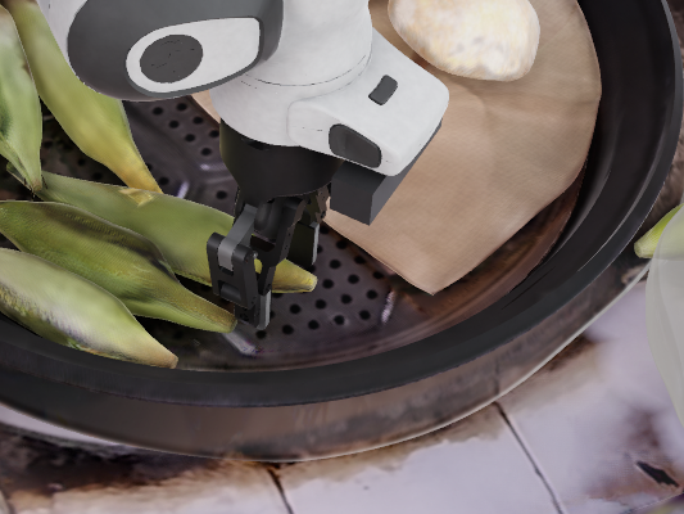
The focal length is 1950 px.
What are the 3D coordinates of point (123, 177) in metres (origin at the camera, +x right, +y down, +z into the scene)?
(-0.143, -0.052, 1.276)

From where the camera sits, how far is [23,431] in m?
1.16

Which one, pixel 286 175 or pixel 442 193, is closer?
pixel 286 175

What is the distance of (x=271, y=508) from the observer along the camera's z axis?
1.13m

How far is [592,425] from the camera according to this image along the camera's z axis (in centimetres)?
119.2

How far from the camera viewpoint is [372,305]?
124.8cm

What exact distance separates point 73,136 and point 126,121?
0.04m

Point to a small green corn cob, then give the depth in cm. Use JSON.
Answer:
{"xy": [39, 228], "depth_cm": 122.1}

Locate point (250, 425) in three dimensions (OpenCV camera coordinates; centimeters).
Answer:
(-5.4, 10.0, 115.6)

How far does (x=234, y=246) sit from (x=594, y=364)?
10.22 inches

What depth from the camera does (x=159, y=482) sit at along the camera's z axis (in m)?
1.14

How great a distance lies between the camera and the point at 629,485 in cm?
116.4

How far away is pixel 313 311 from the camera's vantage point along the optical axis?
124.3cm

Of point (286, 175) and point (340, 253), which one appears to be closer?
point (286, 175)

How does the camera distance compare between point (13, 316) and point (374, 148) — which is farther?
point (13, 316)

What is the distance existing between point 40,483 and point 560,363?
0.33 m

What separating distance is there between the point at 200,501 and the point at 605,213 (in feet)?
1.07

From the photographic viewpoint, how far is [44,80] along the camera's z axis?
1.31 m
